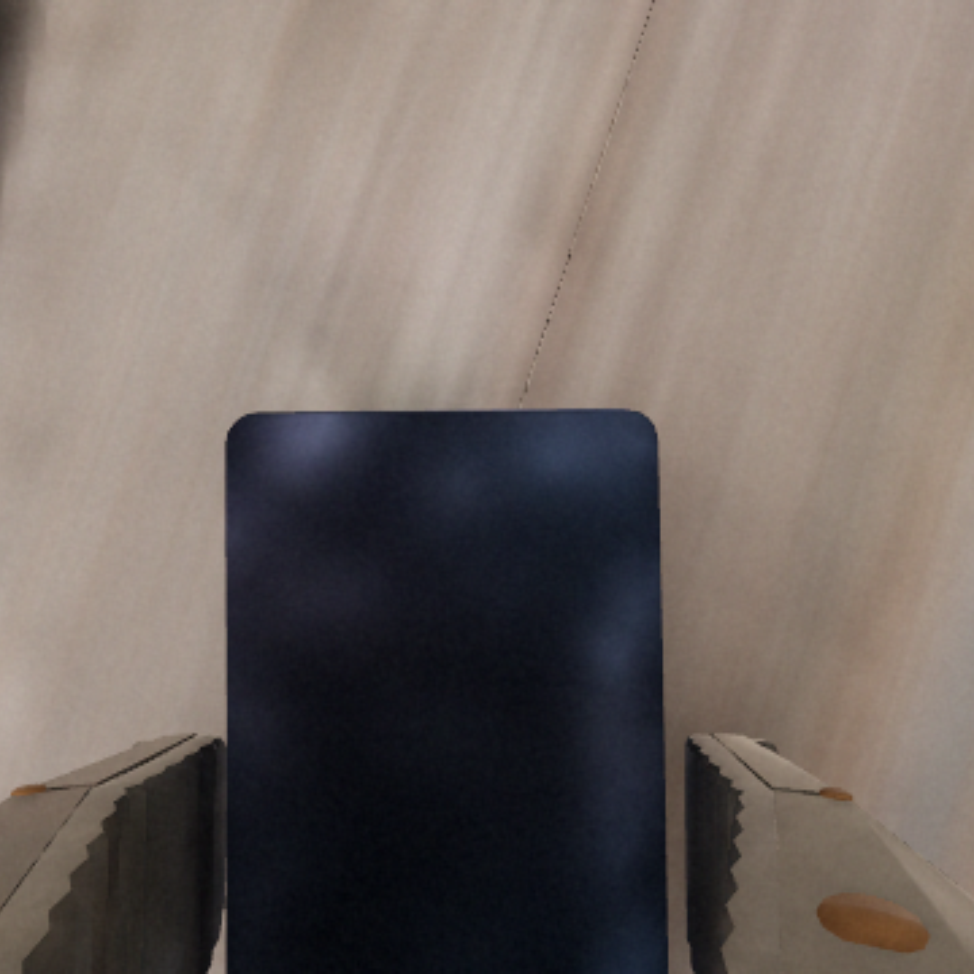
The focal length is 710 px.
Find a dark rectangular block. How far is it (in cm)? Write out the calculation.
Pixel: (415, 583)
Edges: (227, 691), (662, 691)
Size in pixels = 662 - 227 = 435 px
Physical size ≈ 5.8 cm
Distance = focal length · physical size / size in pixels = 710 · 5.8 / 435 = 9.5 cm
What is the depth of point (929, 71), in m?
0.151
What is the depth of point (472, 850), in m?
0.093
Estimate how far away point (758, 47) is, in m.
0.151
